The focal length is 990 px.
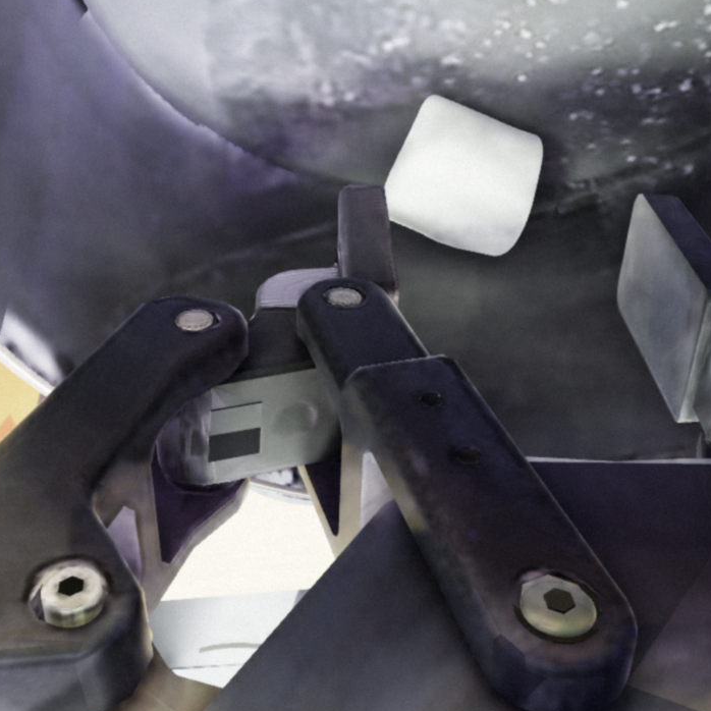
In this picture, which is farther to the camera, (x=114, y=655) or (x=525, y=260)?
(x=525, y=260)

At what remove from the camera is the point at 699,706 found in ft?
0.25

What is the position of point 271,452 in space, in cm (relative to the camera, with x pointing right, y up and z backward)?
(-1.1, -1.2, -12.5)

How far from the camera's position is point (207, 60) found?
0.20 metres

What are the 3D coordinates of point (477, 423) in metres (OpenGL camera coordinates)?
(0.012, -0.006, -0.095)

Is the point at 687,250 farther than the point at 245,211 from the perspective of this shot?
No

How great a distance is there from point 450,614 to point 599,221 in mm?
154

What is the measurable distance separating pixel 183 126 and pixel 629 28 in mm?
91

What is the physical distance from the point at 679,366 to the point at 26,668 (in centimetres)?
10.1

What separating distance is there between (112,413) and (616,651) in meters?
0.06

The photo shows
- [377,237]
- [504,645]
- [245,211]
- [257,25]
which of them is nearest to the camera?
[504,645]

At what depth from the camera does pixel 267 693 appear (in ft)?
0.25

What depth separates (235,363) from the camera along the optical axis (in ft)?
0.38

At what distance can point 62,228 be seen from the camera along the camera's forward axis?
0.537 feet

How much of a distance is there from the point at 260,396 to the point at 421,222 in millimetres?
92

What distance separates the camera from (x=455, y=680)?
3.04 inches

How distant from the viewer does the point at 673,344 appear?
5.79 inches

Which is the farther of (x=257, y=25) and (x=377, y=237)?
(x=257, y=25)

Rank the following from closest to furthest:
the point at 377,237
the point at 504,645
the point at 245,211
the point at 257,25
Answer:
the point at 504,645
the point at 377,237
the point at 257,25
the point at 245,211

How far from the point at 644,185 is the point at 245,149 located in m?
0.09

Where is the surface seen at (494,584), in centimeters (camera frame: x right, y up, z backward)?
(1.1, -1.8, -7.7)

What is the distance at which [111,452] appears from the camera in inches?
3.83

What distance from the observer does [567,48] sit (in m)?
0.19
